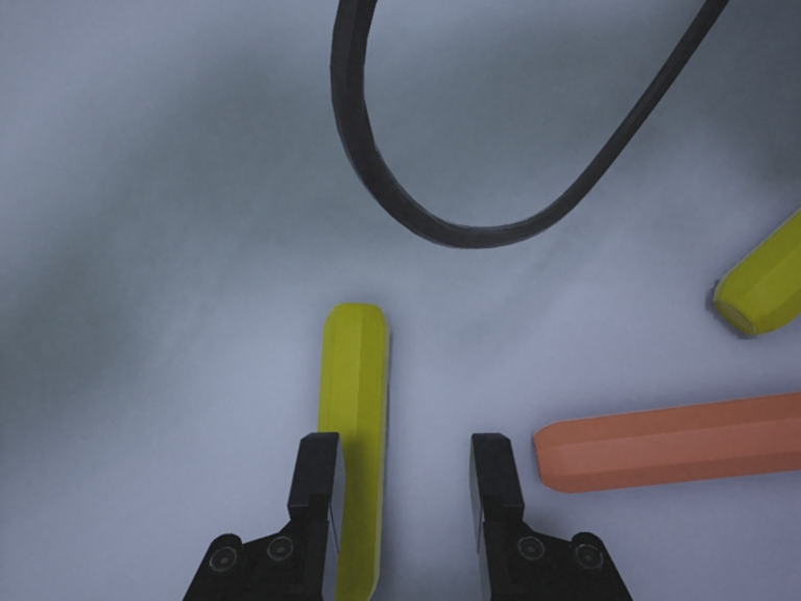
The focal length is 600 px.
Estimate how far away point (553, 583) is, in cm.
10.2
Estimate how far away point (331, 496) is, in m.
0.116
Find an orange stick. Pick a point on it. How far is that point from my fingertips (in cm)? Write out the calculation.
Where the fingertips would meet: at (406, 454), depth ≈ 13.5 cm
Orange stick: at (649, 450), depth ≈ 15.0 cm
Ahead = object depth − fingertip depth = 15.0 − 13.5 = 1.5 cm
Right of the fingertips ≈ 6.1 cm
Down from the fingertips ≈ 0.3 cm
Distance = √(ahead² + right² + down²) = √(1.5² + 6.1² + 0.3²) = 6.3 cm
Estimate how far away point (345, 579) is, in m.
0.159
